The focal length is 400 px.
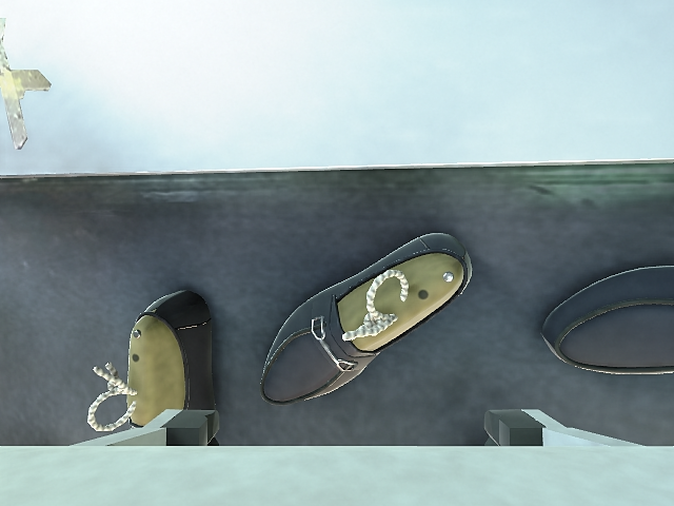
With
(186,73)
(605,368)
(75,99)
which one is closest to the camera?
(605,368)

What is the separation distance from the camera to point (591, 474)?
0.057 meters

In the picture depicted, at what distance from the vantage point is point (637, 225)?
0.329 meters

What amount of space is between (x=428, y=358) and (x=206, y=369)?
229 millimetres

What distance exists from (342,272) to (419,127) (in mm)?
152

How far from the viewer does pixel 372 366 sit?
400 millimetres

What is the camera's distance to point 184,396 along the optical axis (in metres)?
0.394

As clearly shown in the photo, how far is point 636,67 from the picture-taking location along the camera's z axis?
280mm

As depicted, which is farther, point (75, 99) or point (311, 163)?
point (75, 99)

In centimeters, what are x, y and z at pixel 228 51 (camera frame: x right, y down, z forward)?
(-9.4, -17.4, 34.2)

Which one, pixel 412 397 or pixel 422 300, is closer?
pixel 422 300

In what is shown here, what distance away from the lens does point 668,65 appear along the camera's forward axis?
27.6 cm

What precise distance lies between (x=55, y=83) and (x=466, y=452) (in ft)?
1.560

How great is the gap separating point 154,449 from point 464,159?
0.987ft

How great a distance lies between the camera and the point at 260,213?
39.9 centimetres

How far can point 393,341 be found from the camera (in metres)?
0.337

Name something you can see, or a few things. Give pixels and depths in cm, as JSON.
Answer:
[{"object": "black shoe", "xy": [171, 368], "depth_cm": 37.8}]

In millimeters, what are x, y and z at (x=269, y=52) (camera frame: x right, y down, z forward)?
(-57, -169, 334)
